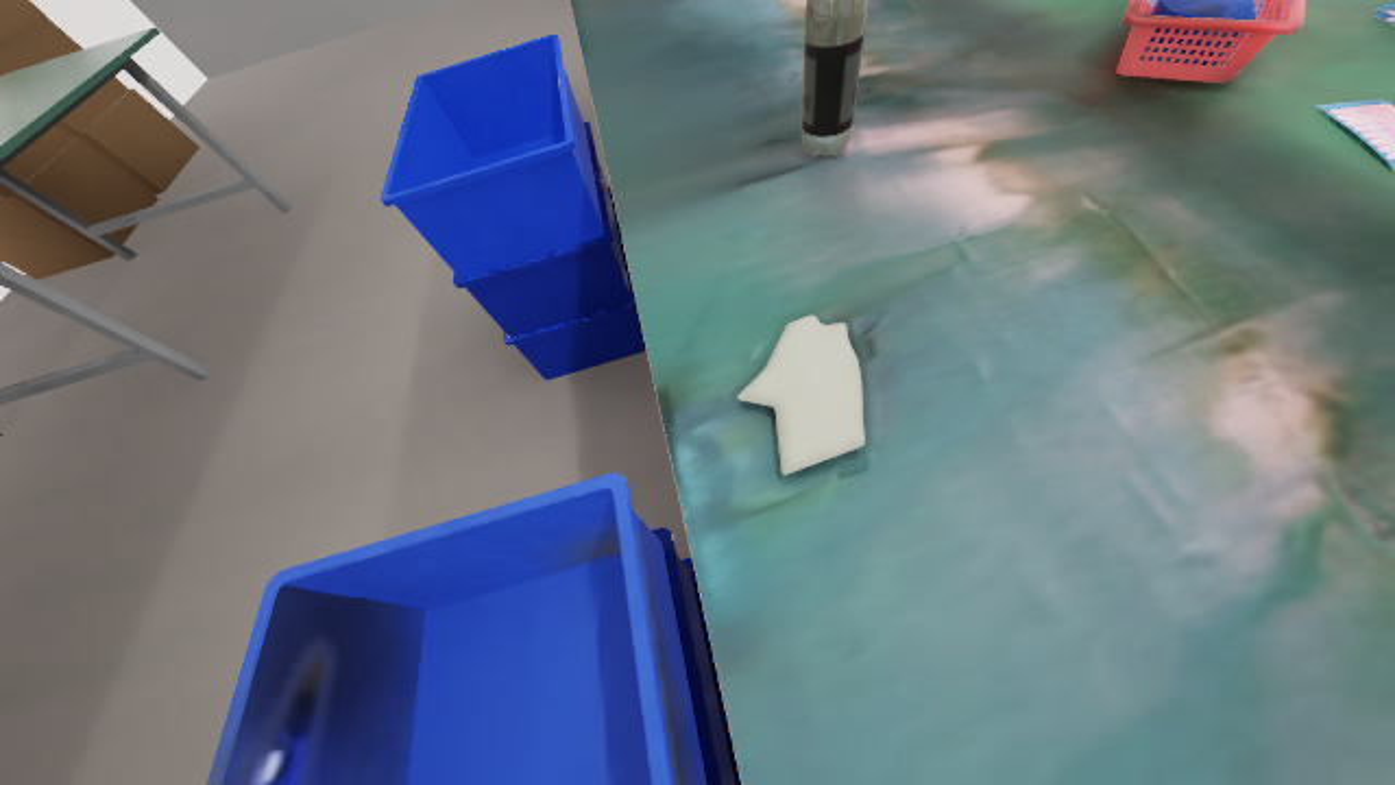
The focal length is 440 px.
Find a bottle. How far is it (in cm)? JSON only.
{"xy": [827, 116], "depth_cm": 52.3}
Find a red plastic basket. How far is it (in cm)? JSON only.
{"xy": [1141, 31], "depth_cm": 51.5}
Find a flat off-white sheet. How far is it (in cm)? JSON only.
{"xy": [818, 406], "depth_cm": 36.8}
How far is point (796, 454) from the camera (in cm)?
34.9
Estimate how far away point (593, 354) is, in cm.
137.1
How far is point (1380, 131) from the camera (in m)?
0.433
